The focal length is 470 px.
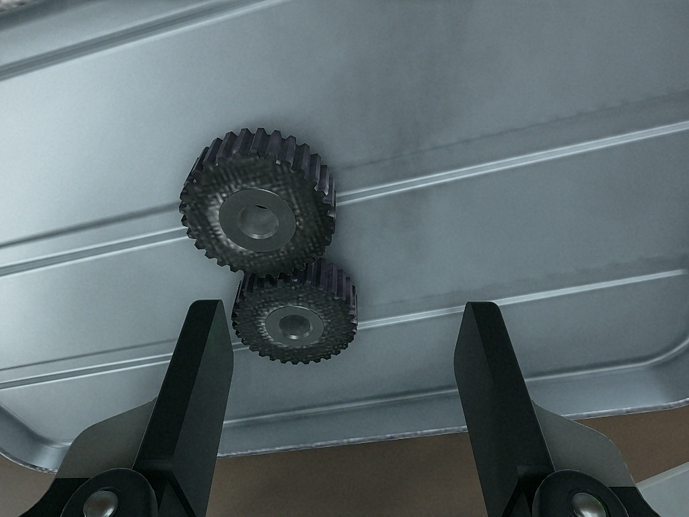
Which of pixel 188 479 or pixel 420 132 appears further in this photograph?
pixel 420 132

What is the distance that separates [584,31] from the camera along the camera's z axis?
0.084 m

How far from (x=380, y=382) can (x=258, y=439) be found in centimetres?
4.9

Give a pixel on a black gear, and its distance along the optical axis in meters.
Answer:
[326,325], 0.118 meters

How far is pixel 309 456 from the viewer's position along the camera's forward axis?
0.627 ft

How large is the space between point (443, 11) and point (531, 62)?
2.0 centimetres

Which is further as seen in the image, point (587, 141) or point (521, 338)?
point (521, 338)

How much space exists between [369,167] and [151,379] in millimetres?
102

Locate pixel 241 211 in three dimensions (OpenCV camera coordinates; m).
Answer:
(-0.021, -0.010, 0.096)

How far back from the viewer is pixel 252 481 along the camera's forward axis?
0.676 feet

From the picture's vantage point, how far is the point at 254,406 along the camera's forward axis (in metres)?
0.161

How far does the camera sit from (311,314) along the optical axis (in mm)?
115

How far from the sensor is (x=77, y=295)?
0.127 m

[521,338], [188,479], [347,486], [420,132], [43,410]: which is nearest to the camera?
[188,479]

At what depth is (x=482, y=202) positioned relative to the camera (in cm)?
10.7

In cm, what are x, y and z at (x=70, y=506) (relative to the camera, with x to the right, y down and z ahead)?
(-3.6, 3.3, 6.2)

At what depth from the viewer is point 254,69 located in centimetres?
8.8

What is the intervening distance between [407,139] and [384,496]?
0.179m
